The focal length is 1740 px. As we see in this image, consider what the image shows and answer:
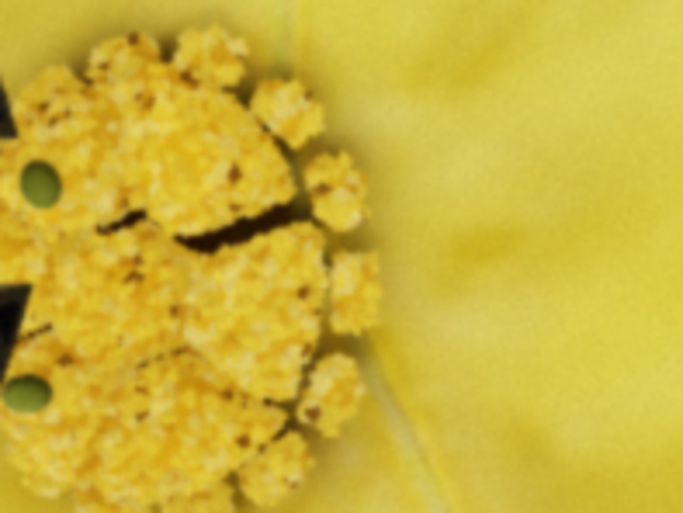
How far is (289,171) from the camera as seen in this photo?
227 mm

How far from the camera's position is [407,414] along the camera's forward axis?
22.3 cm

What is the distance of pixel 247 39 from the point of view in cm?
22.7

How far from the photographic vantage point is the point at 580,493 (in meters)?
0.212

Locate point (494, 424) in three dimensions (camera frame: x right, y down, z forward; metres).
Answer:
(0.019, 0.021, 0.217)

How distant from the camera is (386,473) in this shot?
0.736 ft

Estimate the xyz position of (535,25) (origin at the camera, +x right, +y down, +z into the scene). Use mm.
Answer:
(23, -27, 204)

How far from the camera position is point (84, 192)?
0.712 ft

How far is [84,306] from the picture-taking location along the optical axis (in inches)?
8.56

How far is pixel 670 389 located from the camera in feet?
0.667

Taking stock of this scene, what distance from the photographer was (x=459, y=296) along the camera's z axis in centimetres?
22.0
